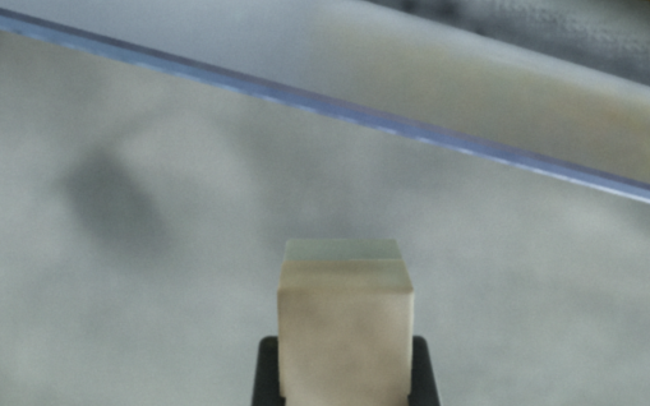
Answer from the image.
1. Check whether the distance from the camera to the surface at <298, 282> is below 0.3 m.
Yes
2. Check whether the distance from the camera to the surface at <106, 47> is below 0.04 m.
No
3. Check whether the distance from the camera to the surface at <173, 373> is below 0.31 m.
Yes
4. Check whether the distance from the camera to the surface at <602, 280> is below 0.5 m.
Yes
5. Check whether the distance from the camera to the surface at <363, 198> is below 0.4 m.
Yes
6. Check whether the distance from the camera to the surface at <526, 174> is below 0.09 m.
No
